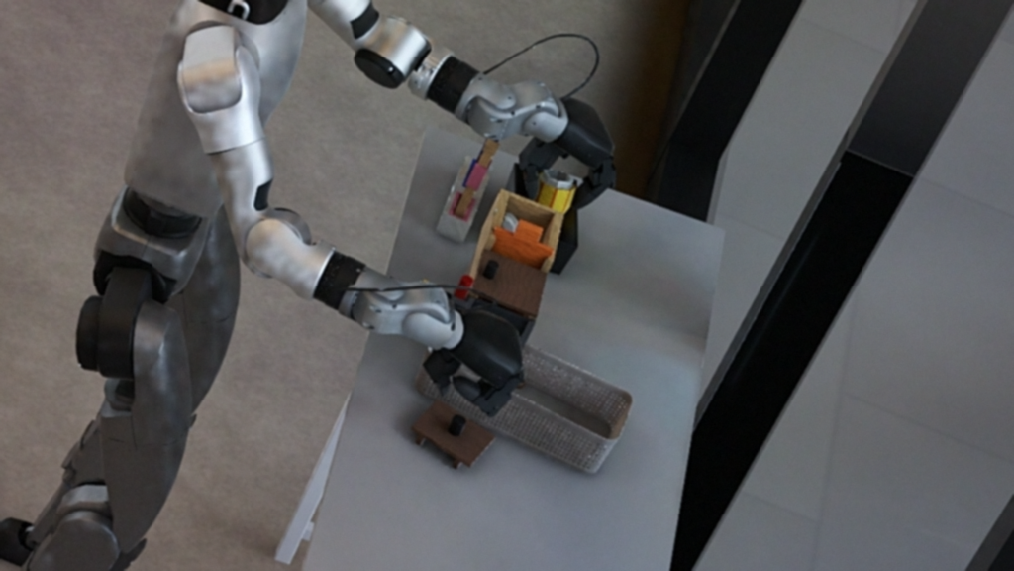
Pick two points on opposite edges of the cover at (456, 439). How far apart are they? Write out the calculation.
Real size ≈ 8.0 cm
Edges: (420, 417), (480, 455)
Apparent size = sqrt((480 - 420)^2 + (455 - 417)^2) = 71 px
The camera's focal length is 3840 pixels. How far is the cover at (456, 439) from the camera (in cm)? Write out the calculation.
Depth = focal length * real size / apparent size = 3840 * 8.0 / 71 = 432.7 cm
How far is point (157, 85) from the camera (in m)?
4.236
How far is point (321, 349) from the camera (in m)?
5.542
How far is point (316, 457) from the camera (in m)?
5.368
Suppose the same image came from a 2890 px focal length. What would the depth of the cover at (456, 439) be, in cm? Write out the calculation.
Depth = focal length * real size / apparent size = 2890 * 8.0 / 71 = 325.6 cm
